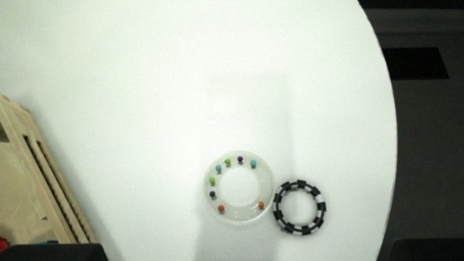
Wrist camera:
> For this image, determine the depth of the transparent ring at [247, 162]. In mm, please.
295mm
> check: width of the transparent ring at [247, 162] < 120mm? Return a boolean.
true
